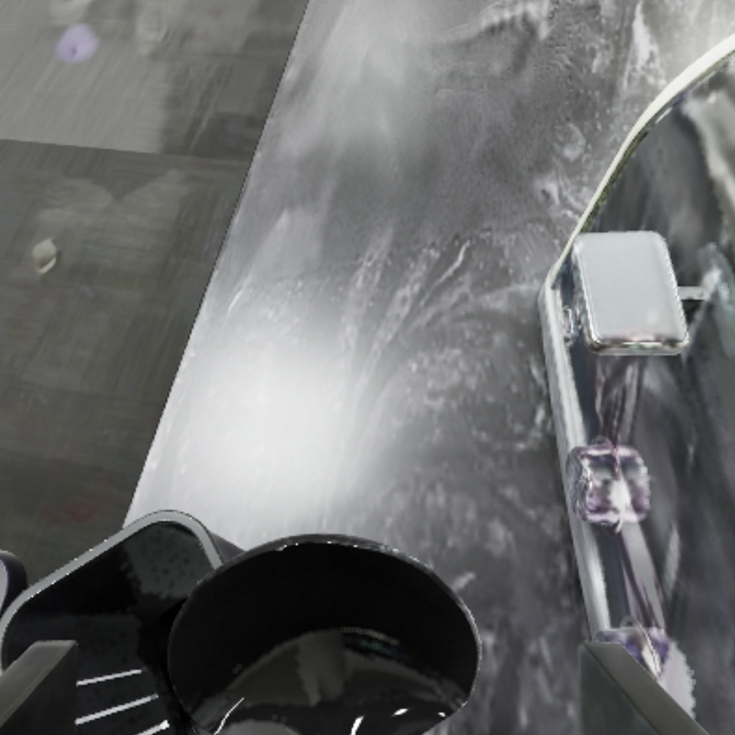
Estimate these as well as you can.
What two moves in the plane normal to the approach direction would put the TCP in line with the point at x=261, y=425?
Left 3.4 centimetres, then up 2.2 centimetres

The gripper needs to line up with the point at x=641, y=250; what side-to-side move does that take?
Right 8.0 centimetres

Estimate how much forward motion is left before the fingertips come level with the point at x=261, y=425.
17.0 centimetres

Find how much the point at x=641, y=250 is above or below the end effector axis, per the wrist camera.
Up 8.4 centimetres

